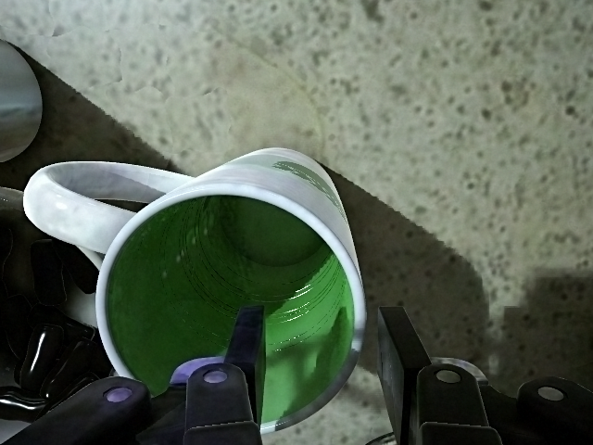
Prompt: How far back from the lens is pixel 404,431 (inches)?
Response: 4.7 in.

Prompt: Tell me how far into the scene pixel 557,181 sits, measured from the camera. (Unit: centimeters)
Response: 29.5 cm.

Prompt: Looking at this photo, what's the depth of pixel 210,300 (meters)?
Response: 0.247 m.

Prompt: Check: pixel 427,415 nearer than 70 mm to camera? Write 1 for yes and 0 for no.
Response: 0

